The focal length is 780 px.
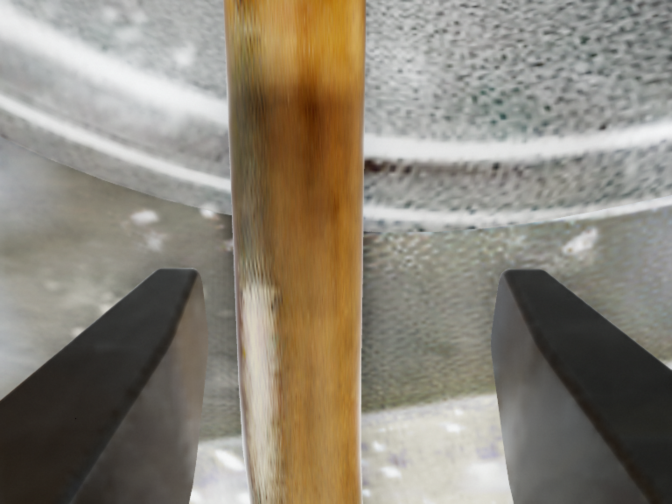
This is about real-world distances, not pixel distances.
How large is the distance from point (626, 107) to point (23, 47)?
0.212 ft

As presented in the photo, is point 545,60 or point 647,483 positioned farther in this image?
point 545,60

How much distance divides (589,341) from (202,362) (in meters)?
0.037

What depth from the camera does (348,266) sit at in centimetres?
8.4

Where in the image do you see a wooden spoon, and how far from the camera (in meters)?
[285,346], 0.086 meters

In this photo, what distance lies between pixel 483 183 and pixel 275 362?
0.102 feet

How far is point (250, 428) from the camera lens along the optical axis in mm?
92

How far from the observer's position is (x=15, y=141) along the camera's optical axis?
8.4 centimetres

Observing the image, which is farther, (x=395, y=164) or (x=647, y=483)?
(x=395, y=164)

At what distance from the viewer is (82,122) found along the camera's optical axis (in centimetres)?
8.3

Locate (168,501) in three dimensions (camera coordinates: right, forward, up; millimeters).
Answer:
(-14, 66, -21)

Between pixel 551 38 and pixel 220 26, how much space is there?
4.2 centimetres

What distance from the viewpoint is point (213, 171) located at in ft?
0.288

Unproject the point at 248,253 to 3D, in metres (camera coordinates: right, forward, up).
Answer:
(-0.009, 0.083, 0.000)

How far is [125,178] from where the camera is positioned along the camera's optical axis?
8.8cm

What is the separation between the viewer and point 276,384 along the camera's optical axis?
3.47 inches

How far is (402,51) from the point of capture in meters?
0.101
